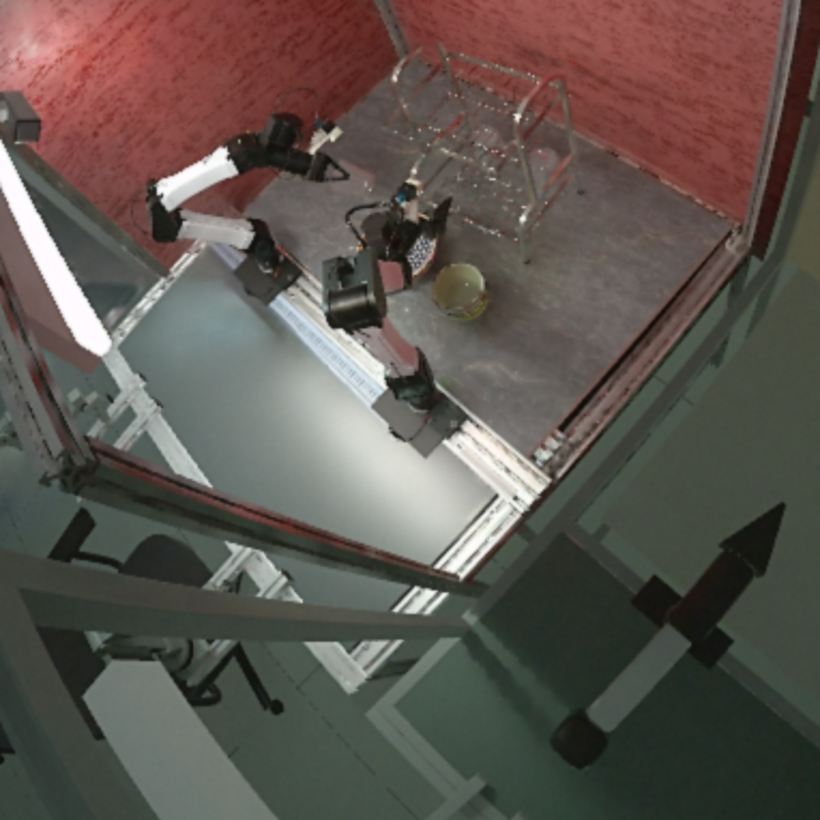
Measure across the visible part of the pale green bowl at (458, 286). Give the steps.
Physical span ≈ 11.3 cm
Opposite edges: (432, 289), (484, 289)
Span in pixels = 484 − 432 = 52 px
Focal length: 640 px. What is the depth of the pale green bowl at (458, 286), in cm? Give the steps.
Distance = focal length × physical span ÷ span in pixels = 640 × 11.3 ÷ 52 = 139.1 cm
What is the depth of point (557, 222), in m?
1.45
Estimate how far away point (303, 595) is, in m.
1.26
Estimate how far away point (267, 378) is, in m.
1.48
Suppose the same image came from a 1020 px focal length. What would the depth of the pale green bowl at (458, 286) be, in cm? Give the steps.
Distance = focal length × physical span ÷ span in pixels = 1020 × 11.3 ÷ 52 = 221.7 cm
